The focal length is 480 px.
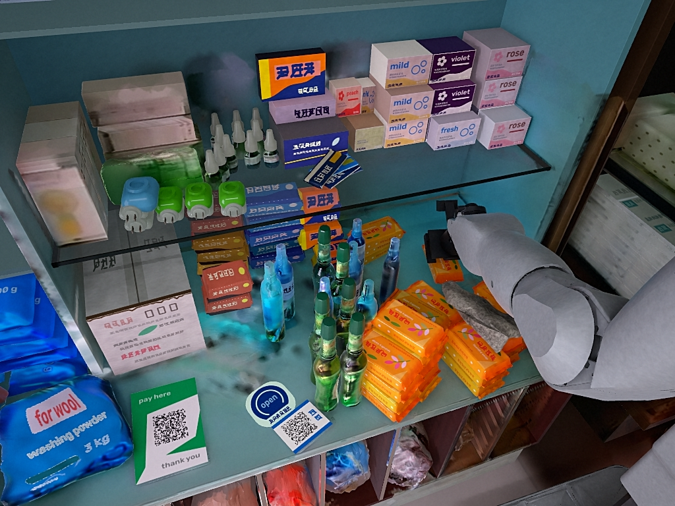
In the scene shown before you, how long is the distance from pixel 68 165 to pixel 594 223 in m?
1.111

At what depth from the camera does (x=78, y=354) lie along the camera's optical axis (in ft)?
3.066

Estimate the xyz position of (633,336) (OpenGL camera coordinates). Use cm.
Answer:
(25.5, -7.2, -41.3)

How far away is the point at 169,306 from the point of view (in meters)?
0.875

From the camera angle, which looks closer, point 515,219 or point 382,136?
point 515,219

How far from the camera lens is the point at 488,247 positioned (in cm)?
73.8

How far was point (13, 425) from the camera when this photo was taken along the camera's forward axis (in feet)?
2.655

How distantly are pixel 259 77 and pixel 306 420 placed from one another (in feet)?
2.176

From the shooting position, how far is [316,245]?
3.726 feet

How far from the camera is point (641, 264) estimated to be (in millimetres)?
1055

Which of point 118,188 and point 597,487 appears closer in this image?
point 118,188

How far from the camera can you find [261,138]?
98.9cm

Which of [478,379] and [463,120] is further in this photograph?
[463,120]

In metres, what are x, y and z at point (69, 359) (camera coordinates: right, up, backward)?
(-0.515, -0.205, -0.922)

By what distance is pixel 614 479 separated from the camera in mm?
1174

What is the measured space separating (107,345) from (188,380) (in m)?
0.163

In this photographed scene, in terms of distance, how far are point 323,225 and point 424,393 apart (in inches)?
14.67
